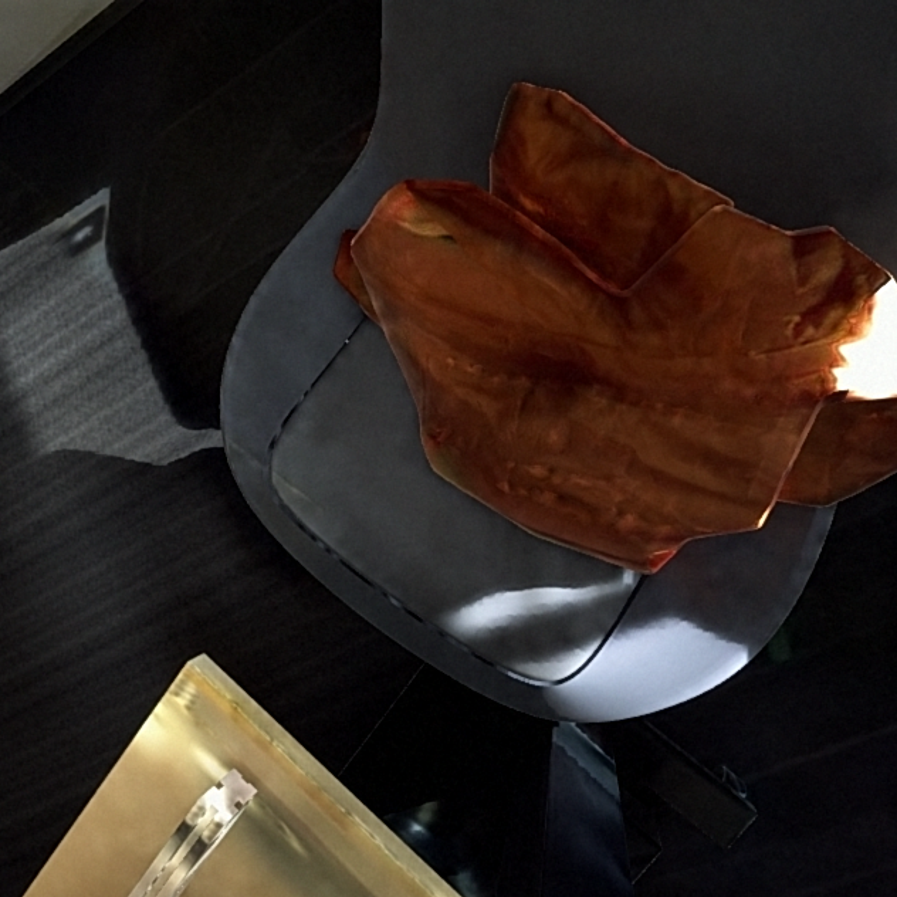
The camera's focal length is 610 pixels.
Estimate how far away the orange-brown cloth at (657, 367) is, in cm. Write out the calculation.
Actual size ~ 49.4 cm
Opposite edges: (366, 222), (881, 480)
Size in pixels = sqrt((881 - 366)**2 + (480 - 222)**2) = 576 px
Distance = focal length * actual size / size in pixels = 610 * 49.4 / 576 = 52.3 cm
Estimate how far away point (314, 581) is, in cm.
117.9
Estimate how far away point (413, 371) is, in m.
0.662
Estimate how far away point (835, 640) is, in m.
0.948
